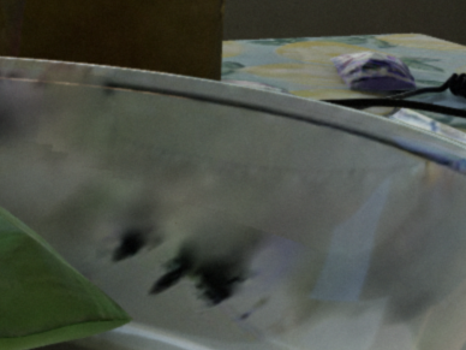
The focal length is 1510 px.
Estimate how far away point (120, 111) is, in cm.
49.8
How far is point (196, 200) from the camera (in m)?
0.479
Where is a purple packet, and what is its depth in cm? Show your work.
Pixel: (380, 70)
Edge pixels: (337, 70), (409, 70)
Size in the image = 409 − 337 = 72 px
Physical size ≈ 4.4 cm
Distance = focal length × physical size / size in the image = 1510 × 4.4 / 72 = 92.3 cm
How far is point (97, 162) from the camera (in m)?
0.491
